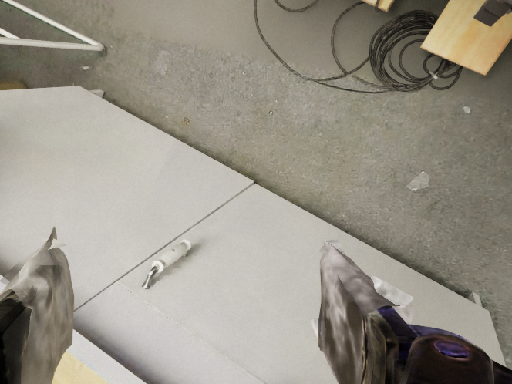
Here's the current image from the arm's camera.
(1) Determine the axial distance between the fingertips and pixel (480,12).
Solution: ~11.5 inches
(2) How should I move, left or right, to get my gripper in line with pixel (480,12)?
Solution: right
